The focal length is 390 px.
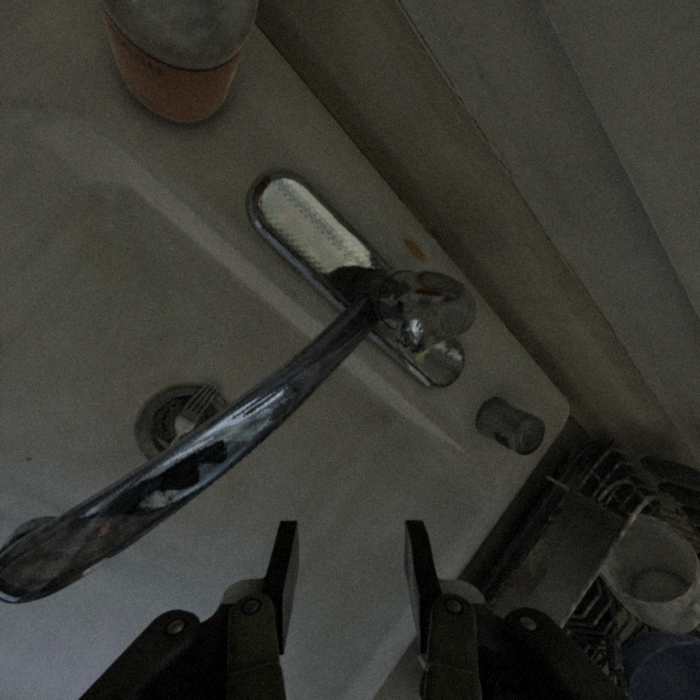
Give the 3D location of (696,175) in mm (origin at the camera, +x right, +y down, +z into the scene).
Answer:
(178, -90, 202)

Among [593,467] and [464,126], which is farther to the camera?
[593,467]

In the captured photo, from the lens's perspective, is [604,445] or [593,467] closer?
[593,467]

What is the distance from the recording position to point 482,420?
41.5 cm

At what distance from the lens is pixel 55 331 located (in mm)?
423

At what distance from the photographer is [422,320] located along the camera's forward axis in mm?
151

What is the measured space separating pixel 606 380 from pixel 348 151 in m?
0.340

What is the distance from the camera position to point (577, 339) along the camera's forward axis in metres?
0.377

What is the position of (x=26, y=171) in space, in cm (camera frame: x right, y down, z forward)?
(-23.7, -13.1, 28.8)

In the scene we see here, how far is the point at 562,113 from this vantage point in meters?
0.233

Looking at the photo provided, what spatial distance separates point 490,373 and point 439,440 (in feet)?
0.418

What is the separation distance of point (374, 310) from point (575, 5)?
188mm

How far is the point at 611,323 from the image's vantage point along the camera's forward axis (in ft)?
1.150

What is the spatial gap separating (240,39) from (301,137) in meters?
0.123

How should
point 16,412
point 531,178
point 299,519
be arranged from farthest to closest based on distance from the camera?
point 299,519 > point 16,412 > point 531,178

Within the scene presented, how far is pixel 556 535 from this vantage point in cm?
41.4

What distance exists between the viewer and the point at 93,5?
0.770ft

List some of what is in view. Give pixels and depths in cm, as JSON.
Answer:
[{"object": "faucet spout", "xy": [139, 500], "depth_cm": 16.1}, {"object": "faucet handle", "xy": [436, 308], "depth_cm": 17.1}, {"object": "chrome air gap cap", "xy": [522, 437], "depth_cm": 38.0}, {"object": "silver fork", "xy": [182, 423], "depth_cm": 50.3}]
